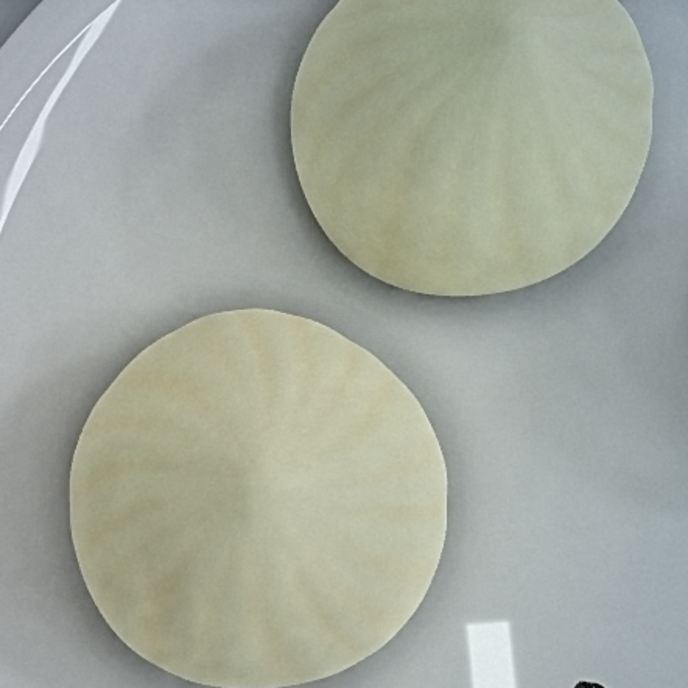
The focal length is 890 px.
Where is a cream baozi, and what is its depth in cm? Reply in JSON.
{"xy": [242, 458], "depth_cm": 16.5}
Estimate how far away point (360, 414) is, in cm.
17.7
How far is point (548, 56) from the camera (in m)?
0.173
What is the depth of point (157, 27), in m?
0.216
